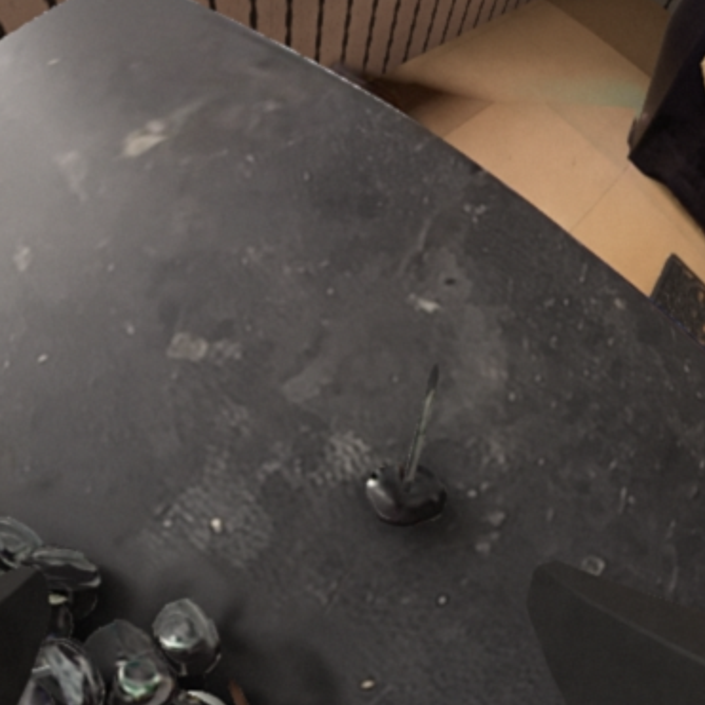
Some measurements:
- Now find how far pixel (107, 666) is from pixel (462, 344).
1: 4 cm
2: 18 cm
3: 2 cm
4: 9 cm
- 2
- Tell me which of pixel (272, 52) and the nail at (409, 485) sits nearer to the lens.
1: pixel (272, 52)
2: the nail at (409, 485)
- 2
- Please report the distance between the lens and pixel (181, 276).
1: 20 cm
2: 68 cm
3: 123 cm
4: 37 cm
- 1
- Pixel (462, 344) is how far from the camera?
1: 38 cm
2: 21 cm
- 2
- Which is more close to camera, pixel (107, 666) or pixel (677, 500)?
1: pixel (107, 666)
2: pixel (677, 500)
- 1
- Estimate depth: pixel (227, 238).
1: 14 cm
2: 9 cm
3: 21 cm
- 3
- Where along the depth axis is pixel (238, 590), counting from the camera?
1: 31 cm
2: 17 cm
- 2
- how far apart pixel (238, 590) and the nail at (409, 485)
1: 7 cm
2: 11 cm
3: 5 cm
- 1
